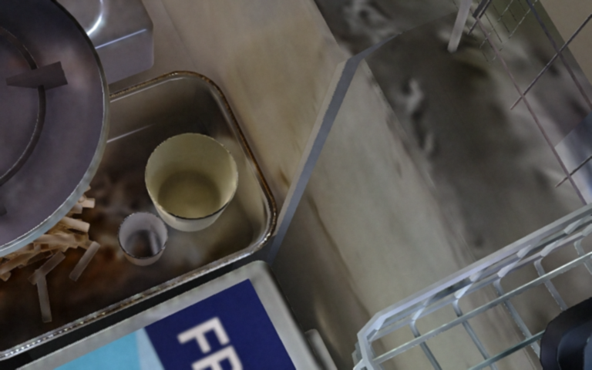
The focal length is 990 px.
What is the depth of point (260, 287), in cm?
80.9
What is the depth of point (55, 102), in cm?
69.5
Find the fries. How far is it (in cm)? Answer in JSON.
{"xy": [65, 240], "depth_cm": 85.6}
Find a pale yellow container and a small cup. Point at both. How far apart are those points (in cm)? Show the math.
Pale yellow container: pixel (183, 166), depth ≈ 91.6 cm
Small cup: pixel (139, 230), depth ≈ 90.5 cm
Gap across the image ≈ 7.1 cm
Depth gap = 91.6 − 90.5 = 1.1 cm
Straight-line distance = √(gap across the image² + depth gap²) = √(7.1² + 1.1²) = 7.2 cm
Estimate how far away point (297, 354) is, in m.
0.793
